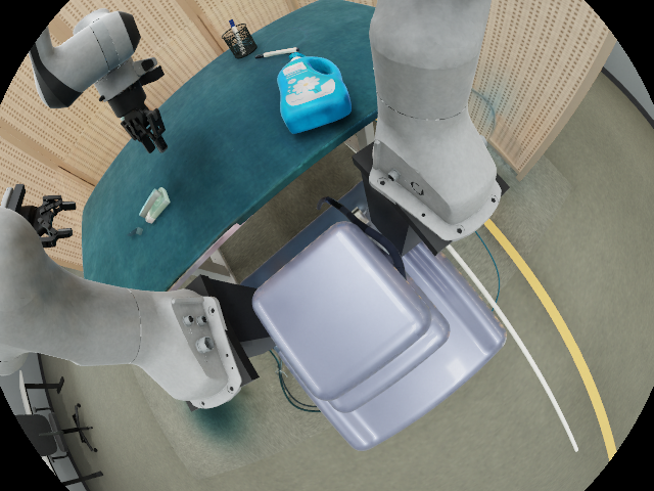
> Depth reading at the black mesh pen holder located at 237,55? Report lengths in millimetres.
Approximately 620 mm.
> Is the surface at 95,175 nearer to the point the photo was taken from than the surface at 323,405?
nope
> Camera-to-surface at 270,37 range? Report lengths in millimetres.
Somewhere near 614 mm.
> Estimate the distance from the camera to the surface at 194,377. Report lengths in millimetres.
Somewhere near 278 mm.
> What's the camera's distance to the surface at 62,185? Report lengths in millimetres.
That's 694 mm.
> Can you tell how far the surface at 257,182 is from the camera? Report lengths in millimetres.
Around 438 mm.
